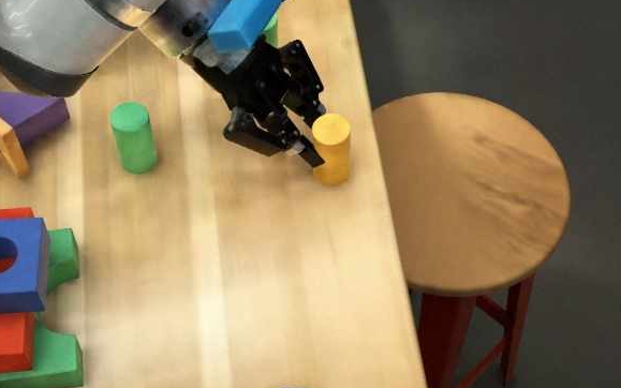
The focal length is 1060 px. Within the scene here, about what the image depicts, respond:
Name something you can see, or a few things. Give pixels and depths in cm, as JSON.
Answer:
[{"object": "green arch block", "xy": [53, 354], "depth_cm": 93.9}, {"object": "orange block", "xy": [0, 132], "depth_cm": 102.8}, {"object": "red rectangular block", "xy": [2, 357], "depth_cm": 90.3}, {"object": "green cylindrical block", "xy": [138, 142], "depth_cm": 104.9}, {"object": "blue block", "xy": [23, 245], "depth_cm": 91.6}, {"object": "orange cylinder", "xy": [336, 140], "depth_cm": 102.7}]

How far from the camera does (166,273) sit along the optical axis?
102.7 centimetres

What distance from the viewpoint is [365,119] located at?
3.726 ft

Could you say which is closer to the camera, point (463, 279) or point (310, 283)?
point (310, 283)

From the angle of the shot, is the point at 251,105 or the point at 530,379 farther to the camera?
the point at 530,379

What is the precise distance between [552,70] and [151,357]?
174.0 cm

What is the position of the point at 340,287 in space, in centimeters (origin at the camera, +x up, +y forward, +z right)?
(-9.0, 102.0, 2.9)

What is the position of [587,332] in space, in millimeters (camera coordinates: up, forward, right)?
(-279, 2132, 555)

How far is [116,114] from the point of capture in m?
1.04

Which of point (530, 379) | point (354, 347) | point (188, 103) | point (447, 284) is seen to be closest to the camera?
point (354, 347)

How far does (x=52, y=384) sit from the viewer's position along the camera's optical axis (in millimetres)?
946

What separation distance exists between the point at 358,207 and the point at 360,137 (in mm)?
88

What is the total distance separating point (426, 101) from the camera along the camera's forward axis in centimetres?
160.4

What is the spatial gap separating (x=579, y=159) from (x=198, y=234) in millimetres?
1494

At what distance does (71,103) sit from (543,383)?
49.63 inches

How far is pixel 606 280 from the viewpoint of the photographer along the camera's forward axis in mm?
2197

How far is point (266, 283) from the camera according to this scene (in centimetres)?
102.2

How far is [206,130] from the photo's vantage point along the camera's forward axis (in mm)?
1126
